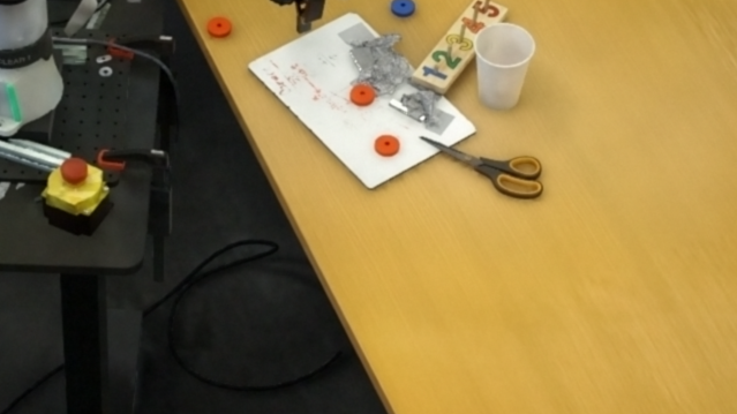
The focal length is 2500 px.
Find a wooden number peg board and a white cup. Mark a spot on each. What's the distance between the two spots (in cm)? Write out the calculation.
Wooden number peg board: at (450, 47), depth ≈ 370.5 cm
White cup: at (502, 67), depth ≈ 359.8 cm
Gap in the image plane ≈ 8.0 cm
Depth gap = 370.5 − 359.8 = 10.7 cm
Straight-line distance = √(gap in the image plane² + depth gap²) = √(8.0² + 10.7²) = 13.4 cm
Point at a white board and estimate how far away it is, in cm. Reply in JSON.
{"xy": [331, 74], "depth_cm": 371.1}
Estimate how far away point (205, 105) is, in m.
5.038
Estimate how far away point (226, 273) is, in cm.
475.9
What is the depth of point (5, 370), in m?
4.591
